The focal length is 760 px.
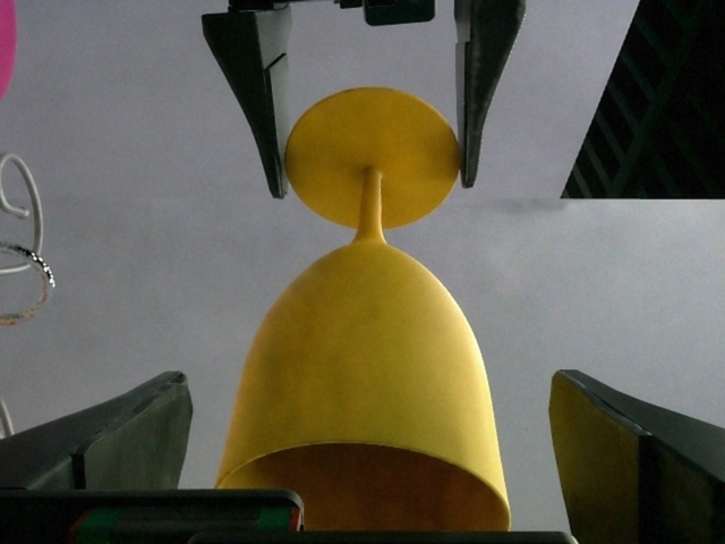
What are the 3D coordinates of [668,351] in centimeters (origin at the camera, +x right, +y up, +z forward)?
(36.8, -9.6, 91.1)

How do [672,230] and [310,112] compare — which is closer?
[310,112]

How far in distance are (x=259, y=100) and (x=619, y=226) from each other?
87.2cm

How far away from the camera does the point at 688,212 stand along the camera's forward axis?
3.705ft

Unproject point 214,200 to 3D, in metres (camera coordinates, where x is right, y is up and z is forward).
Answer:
(-0.197, 0.096, 1.011)

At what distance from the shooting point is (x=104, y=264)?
2.946 feet

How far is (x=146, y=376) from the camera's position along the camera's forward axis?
788mm

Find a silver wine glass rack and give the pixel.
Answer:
(40, 306)

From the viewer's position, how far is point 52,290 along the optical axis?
0.874 ft

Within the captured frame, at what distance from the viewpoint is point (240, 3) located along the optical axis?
13.70 inches

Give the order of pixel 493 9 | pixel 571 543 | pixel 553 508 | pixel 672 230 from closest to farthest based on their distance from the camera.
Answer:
1. pixel 571 543
2. pixel 493 9
3. pixel 553 508
4. pixel 672 230

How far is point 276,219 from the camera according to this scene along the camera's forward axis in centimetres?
99.8

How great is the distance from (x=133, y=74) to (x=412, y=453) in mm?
725

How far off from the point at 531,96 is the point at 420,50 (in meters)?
0.169

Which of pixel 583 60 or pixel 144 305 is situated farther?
pixel 583 60

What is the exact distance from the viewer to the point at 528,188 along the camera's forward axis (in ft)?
3.575

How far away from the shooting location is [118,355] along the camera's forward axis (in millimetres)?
804

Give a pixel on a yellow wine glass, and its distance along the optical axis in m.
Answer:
[399,397], 0.195 m

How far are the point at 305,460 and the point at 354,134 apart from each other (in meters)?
0.134
